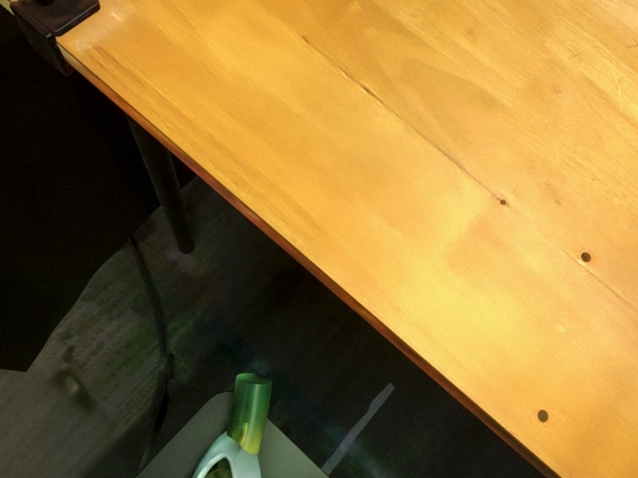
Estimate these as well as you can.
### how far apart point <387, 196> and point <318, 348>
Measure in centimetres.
86.3 cm.

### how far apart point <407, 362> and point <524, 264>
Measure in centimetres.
87.6 cm.

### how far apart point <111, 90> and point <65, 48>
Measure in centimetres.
5.0 cm.

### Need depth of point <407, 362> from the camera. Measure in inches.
49.9 in.

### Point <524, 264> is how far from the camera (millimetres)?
434 mm.

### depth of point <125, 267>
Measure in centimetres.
123.8 cm.

